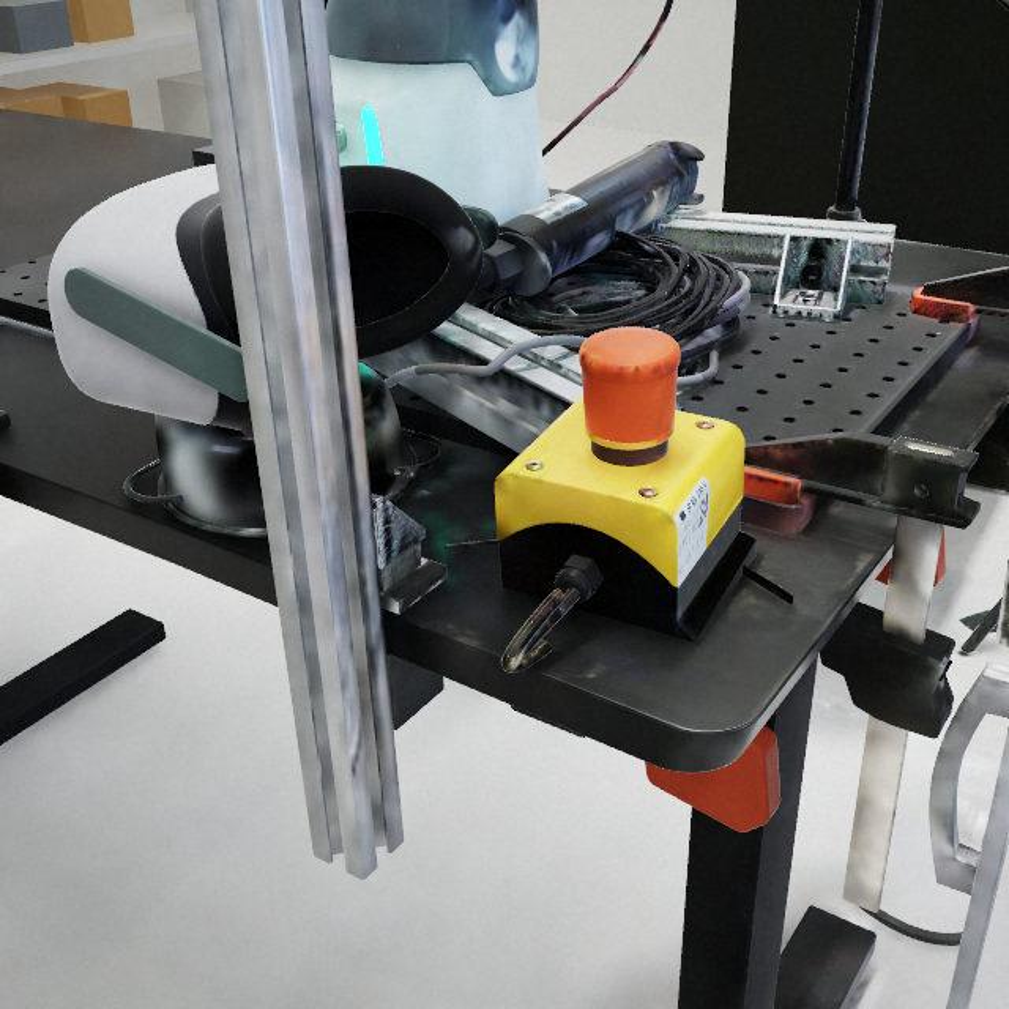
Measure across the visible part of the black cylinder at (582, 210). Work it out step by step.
True size ≈ 4.2 cm
Opposite edges: (569, 187), (603, 248)
Size in pixels = √((603 − 569)² + (248 − 187)²) = 70 px
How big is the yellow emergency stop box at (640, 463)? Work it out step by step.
True size ≈ 11.0 cm
Opposite edges: (597, 614), (676, 342)
Size in pixels = √((676 − 597)² + (614 − 342)²) = 283 px
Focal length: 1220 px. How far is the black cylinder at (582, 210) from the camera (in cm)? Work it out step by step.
Distance = focal length × true size ÷ size in pixels = 1220 × 4.2 ÷ 70 = 73.2 cm
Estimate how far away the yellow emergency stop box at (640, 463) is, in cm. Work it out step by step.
Distance = focal length × true size ÷ size in pixels = 1220 × 11.0 ÷ 283 = 47.4 cm
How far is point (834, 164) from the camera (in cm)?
195.6
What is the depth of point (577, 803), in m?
1.408
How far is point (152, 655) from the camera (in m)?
1.682
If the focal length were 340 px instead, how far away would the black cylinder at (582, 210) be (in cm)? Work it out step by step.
Distance = focal length × true size ÷ size in pixels = 340 × 4.2 ÷ 70 = 20.4 cm
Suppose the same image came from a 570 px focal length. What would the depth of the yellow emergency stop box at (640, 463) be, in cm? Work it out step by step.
Distance = focal length × true size ÷ size in pixels = 570 × 11.0 ÷ 283 = 22.2 cm
